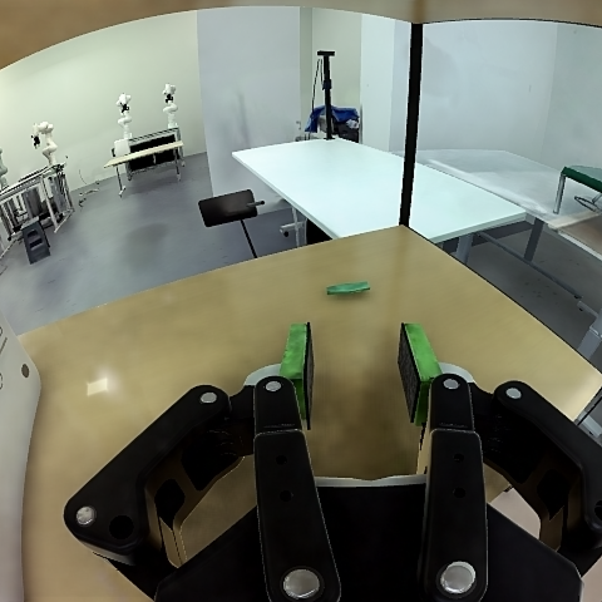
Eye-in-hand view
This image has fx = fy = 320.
Query: Is point (513, 316) less than 50 millimetres from where the fingers end?
Result: no
Query: Is the gap between the fingertips and point (395, 280) smaller than 200 millimetres?
Result: yes
Query: what's the side-to-side gap from the fingers to point (448, 336)
(in millimetres)
Result: 49 millimetres to the right
Query: Tell me the along-axis distance from the gripper's tips to point (448, 336). (in millimetres)
Result: about 21 millimetres
